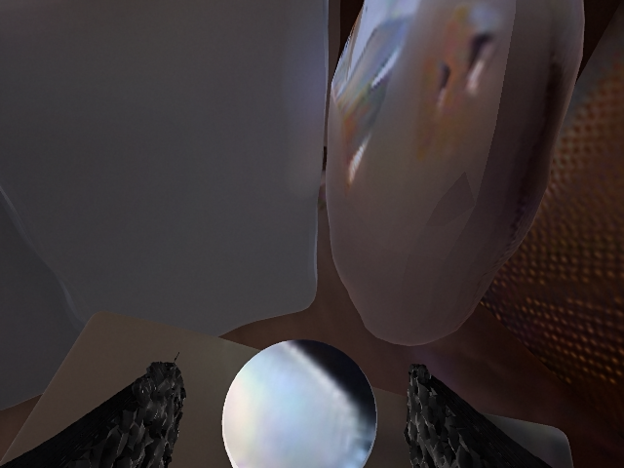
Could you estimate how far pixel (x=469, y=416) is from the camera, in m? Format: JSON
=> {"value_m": 0.069}
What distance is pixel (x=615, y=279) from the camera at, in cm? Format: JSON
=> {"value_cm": 24.1}
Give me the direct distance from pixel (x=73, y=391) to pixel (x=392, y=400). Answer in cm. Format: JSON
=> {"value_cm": 9.6}
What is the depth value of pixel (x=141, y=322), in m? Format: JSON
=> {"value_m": 0.130}
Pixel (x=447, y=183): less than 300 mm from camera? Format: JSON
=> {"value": true}
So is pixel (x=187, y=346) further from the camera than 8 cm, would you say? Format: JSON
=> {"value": true}
